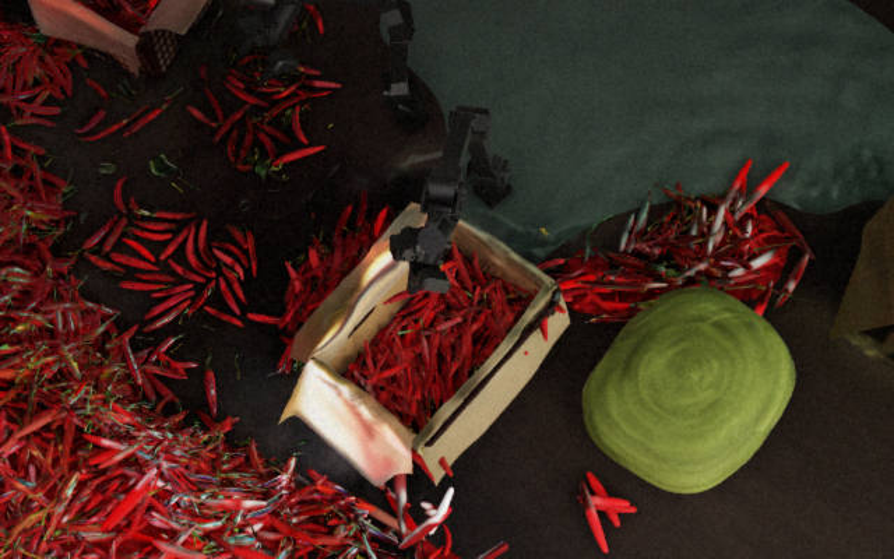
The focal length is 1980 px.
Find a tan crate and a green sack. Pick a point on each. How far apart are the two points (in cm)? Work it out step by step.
Tan crate: pixel (373, 424), depth ≈ 396.7 cm
Green sack: pixel (687, 410), depth ≈ 399.0 cm
Difference across the image ≈ 63.3 cm
Depth difference = 399.0 − 396.7 = 2.3 cm
Straight-line distance = √(difference across the image² + depth difference²) = √(63.3² + 2.3²) = 63.3 cm
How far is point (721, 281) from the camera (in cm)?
421.4
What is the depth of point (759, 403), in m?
3.999
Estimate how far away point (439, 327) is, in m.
4.152
